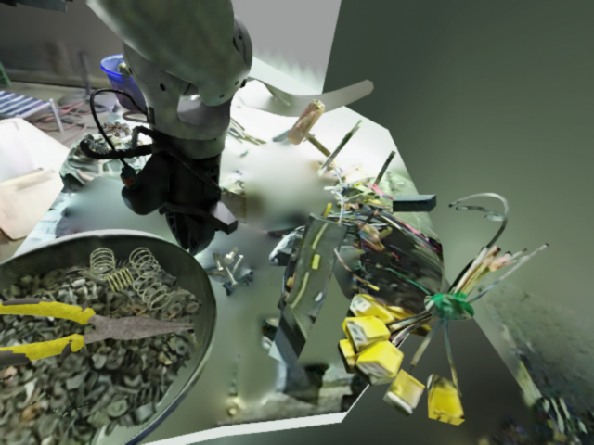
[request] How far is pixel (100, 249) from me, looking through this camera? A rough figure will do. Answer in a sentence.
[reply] Pixel (100, 249) lies at roughly 38 centimetres from the camera.
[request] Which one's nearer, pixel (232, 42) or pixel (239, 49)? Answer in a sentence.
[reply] Measured from the camera, the closer of pixel (232, 42) and pixel (239, 49) is pixel (232, 42).
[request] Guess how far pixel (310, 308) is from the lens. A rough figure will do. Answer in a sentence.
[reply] From the lens, pixel (310, 308) is about 30 centimetres away.
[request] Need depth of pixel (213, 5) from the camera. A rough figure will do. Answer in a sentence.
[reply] The z-distance from the camera to pixel (213, 5) is 20 centimetres.
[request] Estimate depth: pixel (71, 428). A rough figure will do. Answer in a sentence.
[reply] Pixel (71, 428) lies at roughly 26 centimetres from the camera.
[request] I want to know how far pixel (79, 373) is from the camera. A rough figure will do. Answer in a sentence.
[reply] The camera sees pixel (79, 373) at a depth of 29 centimetres.
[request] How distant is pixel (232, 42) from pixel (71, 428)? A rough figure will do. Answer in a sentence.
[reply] The direct distance between pixel (71, 428) and pixel (232, 42) works out to 35 centimetres.
